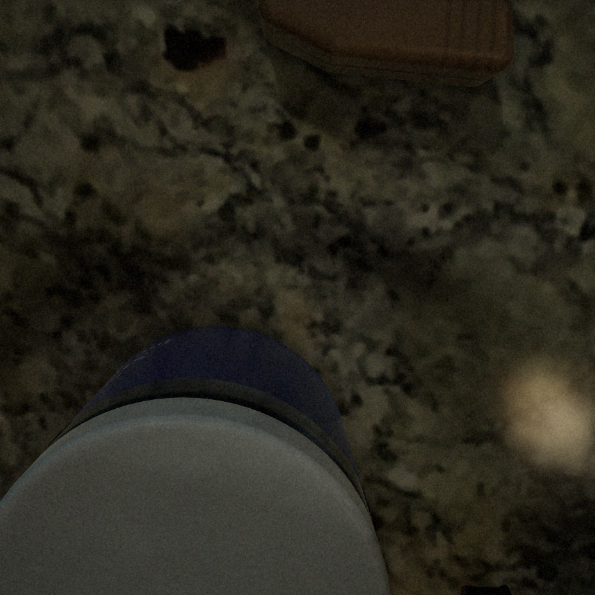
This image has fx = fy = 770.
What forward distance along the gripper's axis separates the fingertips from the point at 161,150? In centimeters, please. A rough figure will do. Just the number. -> 8
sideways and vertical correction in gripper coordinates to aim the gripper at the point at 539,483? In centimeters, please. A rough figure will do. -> 8 to the right, then 2 down
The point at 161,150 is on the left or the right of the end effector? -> left
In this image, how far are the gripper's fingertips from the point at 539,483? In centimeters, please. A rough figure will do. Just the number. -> 11
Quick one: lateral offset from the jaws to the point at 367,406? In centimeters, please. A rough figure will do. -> 4 to the right
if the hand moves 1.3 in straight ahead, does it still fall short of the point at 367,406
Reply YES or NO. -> YES
